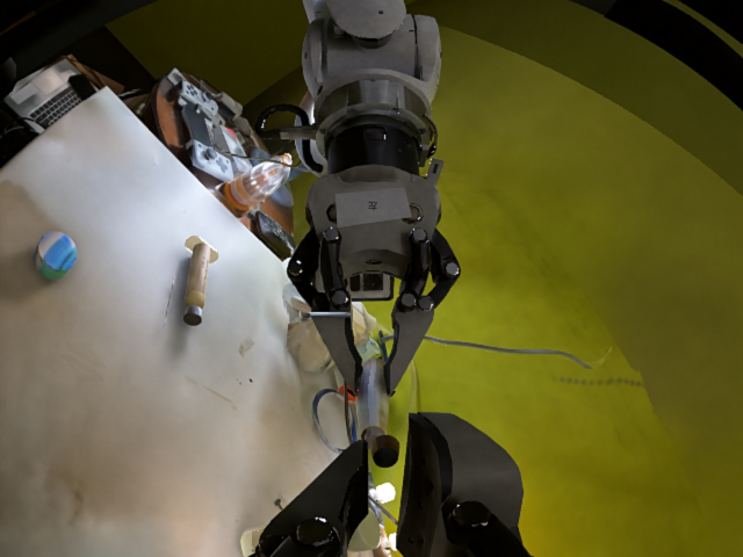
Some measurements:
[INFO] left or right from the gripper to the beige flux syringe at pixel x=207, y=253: left
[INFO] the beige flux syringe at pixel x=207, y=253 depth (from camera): 335 millimetres
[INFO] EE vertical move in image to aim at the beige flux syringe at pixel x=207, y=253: up
